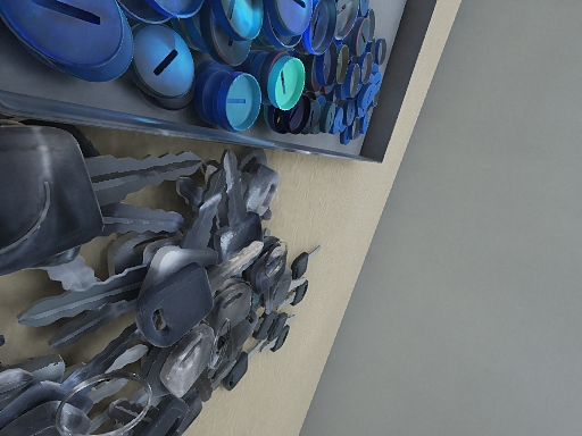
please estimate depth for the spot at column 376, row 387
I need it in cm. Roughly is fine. Close to 62 centimeters.
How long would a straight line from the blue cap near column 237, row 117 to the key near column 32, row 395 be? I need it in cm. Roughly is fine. Roughly 10 centimeters.
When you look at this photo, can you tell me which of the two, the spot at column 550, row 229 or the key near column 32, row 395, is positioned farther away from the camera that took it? The spot at column 550, row 229 is more distant.
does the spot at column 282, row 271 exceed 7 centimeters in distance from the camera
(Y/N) Y
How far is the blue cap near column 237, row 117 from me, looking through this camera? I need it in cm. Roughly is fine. It's roughly 9 centimeters from the lens.
